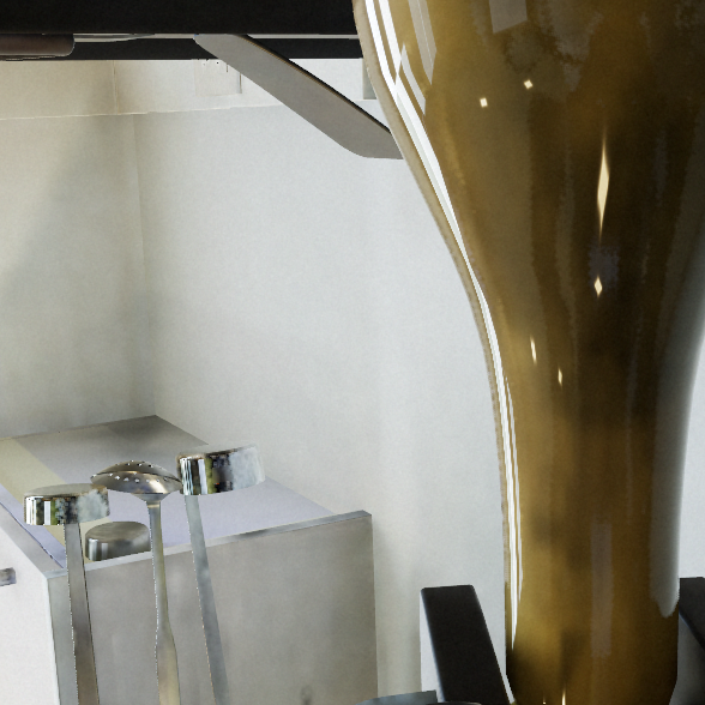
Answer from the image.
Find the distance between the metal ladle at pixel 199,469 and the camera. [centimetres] 103.2 centimetres
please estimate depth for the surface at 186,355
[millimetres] 1655 millimetres
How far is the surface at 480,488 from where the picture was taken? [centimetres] 106.0 centimetres
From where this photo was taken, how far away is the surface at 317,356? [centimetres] 130.9 centimetres
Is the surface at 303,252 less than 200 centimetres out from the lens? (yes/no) yes
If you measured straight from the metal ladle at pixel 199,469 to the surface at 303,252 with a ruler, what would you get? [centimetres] 34.9 centimetres
